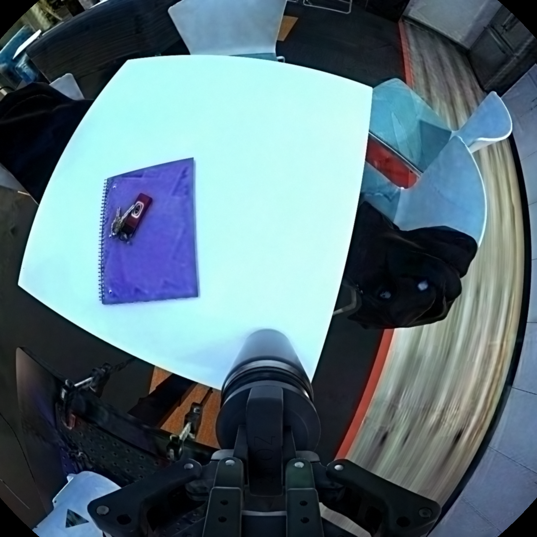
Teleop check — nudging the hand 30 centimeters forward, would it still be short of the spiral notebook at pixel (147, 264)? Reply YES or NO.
NO
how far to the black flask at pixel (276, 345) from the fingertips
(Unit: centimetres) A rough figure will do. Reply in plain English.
About 13 centimeters straight-line.
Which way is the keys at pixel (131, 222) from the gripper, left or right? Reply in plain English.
It's left for the keys.
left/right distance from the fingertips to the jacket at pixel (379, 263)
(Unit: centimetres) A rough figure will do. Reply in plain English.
My estimate is 23 centimeters right.
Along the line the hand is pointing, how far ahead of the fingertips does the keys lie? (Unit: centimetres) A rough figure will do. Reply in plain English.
Approx. 24 centimeters.
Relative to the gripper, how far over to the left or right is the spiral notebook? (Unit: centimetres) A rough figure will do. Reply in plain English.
Estimate: 21 centimeters left.
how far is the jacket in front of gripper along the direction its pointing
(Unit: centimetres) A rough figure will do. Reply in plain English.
I'd say 33 centimeters.
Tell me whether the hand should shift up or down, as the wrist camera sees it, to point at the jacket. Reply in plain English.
Looks like up.
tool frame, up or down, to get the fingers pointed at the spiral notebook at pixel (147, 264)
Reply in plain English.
Go up.
